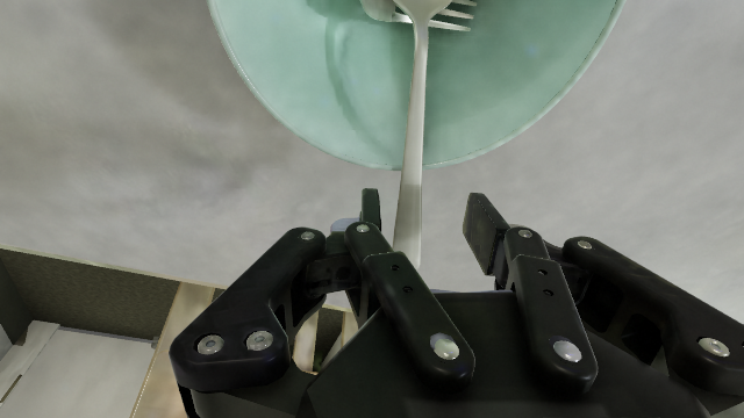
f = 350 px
wrist camera vertical offset from the gripper axis to the point at x=430, y=113 Answer: A correction of 1.4 inches up.
in gripper-cam coordinates, is the point at x=50, y=52 an up move or a down move? Answer: Up from the camera's view.
Compute the x-y correction (end-effector frame, no approach) needed to point the gripper at the point at x=236, y=223. Answer: Go 5.2 inches to the left and 2.6 inches down.
What is the depth value of the point at x=50, y=52? Answer: Roughly 8.1 inches from the viewpoint.
Is the point at x=236, y=223 beyond where the jaws end up after a 2 inches advance along their pointing direction? Yes or no? Answer: yes
distance left right from fingers to the point at x=430, y=113? Answer: Close to 0.4 inches to the right.
What is the forward (approach-axis) distance from the jaw tips to the point at x=430, y=113? Answer: 1.6 inches.
